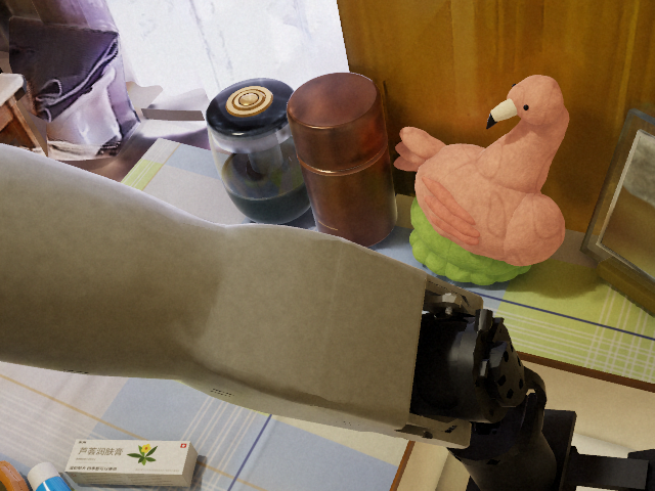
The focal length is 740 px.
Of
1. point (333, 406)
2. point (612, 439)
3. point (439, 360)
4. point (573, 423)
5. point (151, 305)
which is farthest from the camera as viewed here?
point (612, 439)

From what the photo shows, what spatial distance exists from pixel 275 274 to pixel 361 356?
0.062 metres

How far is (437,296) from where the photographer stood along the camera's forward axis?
17.09 inches

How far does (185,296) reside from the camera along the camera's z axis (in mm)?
360

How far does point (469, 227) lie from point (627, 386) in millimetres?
238

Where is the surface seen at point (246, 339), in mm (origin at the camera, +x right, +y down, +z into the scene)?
(-40, 46, 366)

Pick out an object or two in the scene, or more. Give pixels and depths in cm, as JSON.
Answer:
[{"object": "pink animal toy", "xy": [488, 203], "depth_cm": 76.6}, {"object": "brown thermos jar", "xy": [370, 202], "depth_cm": 86.8}, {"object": "white ointment carton", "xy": [90, 470], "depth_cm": 74.6}]

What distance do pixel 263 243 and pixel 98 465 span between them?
18.52 inches

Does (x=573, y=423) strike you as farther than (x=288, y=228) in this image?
Yes

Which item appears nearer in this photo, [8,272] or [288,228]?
[8,272]

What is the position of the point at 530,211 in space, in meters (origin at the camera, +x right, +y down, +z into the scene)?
(0.207, -0.035, 0.760)

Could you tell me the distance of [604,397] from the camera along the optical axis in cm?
63.9

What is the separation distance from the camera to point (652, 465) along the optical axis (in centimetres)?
46.7

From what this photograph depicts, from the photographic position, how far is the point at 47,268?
1.094 ft

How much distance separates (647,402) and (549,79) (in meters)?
0.307

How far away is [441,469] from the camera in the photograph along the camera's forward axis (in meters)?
0.707

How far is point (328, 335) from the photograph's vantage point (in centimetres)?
38.2

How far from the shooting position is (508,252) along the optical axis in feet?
2.562
